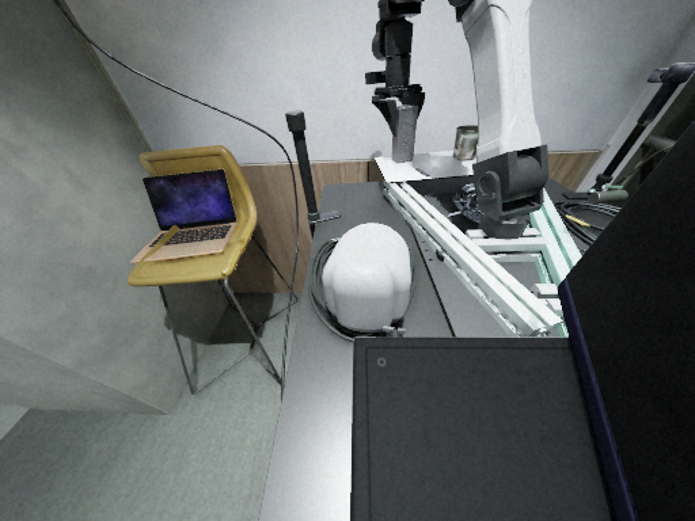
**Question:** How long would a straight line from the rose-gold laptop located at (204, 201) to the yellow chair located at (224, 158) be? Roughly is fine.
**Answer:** 19 centimetres

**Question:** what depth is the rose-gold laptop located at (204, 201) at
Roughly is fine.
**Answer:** 90 centimetres

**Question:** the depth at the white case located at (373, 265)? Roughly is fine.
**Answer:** 23 centimetres

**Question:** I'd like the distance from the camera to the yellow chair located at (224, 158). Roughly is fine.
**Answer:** 86 centimetres

